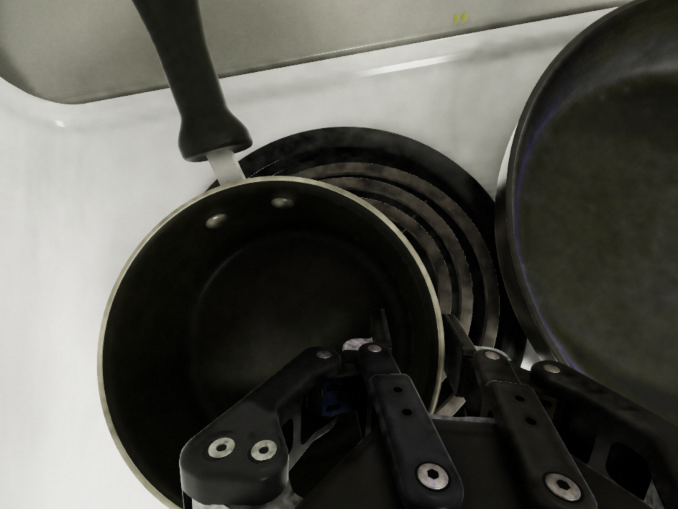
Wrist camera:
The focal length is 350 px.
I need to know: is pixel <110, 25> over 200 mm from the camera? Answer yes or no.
Yes
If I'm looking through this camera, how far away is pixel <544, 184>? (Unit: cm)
Approx. 20.6 cm
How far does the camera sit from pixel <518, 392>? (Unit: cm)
Approx. 9.6 cm
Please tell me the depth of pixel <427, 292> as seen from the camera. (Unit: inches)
Approx. 5.5 in
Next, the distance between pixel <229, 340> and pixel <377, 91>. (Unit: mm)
Approx. 194 mm
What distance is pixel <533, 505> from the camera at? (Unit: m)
Approx. 0.067 m
